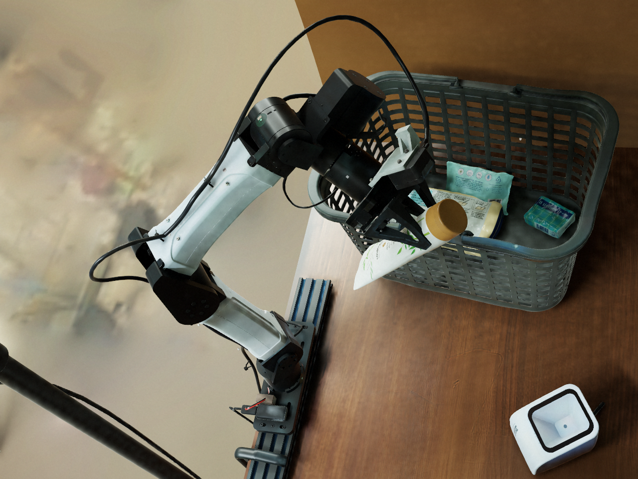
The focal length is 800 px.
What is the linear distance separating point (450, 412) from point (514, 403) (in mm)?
102

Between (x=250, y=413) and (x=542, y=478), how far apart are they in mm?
471

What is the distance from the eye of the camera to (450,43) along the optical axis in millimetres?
1364

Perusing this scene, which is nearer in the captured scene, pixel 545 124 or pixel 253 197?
pixel 253 197

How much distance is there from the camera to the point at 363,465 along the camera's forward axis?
1.281 m

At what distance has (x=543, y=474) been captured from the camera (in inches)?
47.42

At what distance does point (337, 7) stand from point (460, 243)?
48.0cm

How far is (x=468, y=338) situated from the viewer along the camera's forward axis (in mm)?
1351

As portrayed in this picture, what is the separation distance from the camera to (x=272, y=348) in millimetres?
1212

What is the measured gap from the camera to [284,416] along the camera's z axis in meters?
1.302

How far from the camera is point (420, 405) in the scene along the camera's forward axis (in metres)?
1.309

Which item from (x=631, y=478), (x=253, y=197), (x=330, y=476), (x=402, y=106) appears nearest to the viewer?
(x=253, y=197)

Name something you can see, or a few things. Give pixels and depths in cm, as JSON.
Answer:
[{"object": "dark grey plastic basket", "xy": [525, 279], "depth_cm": 120.8}, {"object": "black cable", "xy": [103, 409], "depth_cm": 90.4}, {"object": "white barcode scanner", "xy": [541, 432], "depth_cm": 118.0}, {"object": "small tissue pack", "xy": [547, 208], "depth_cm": 138.9}, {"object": "white tube", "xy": [449, 225], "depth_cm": 95.8}, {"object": "teal wipes pack", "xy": [500, 183], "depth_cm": 139.7}]

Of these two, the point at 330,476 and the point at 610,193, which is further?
the point at 610,193

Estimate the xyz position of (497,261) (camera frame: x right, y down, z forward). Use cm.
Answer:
(26.6, 3.3, 118.6)

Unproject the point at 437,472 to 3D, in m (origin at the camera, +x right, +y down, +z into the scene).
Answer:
(0.186, 0.364, 1.245)

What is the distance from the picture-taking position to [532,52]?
1340 millimetres

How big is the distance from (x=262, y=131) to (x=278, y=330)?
389mm
